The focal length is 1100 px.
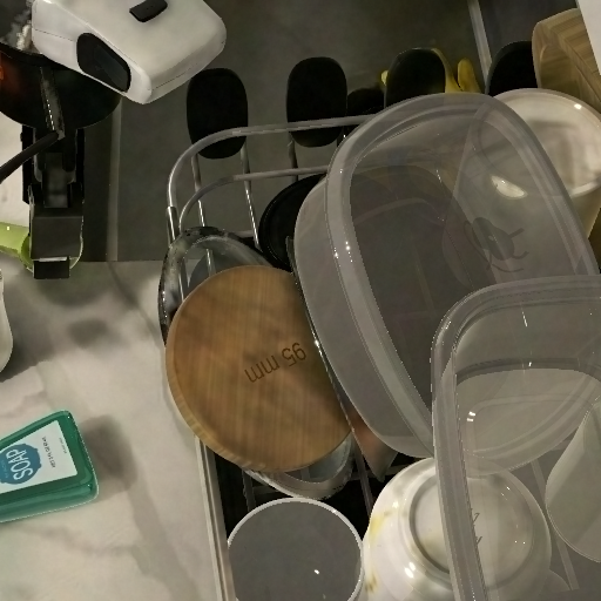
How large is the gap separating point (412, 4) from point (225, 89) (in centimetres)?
66.0

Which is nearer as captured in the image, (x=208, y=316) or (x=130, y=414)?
(x=208, y=316)

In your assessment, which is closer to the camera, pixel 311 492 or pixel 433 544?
pixel 433 544

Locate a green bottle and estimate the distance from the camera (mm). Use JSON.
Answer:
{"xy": [32, 468], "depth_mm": 597}

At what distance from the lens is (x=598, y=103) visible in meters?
0.598

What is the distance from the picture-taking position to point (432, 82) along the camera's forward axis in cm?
64.9

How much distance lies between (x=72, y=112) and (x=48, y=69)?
3.4cm

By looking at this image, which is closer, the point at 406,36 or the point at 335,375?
the point at 335,375

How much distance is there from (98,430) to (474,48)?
2.336 feet

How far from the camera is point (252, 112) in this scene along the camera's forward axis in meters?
1.124

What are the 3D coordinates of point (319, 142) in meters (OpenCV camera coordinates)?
(0.012, -0.095, 0.662)

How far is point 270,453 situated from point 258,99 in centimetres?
70.7

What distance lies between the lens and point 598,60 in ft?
1.002

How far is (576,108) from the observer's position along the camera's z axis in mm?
601

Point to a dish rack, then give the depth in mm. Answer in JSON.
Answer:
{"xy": [221, 126], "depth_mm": 642}

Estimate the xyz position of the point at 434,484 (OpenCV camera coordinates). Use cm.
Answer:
(5.8, 7.9, 47.5)

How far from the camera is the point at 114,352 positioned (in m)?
0.678

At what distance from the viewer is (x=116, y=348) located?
0.680m

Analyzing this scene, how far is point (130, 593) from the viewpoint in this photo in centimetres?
59.3
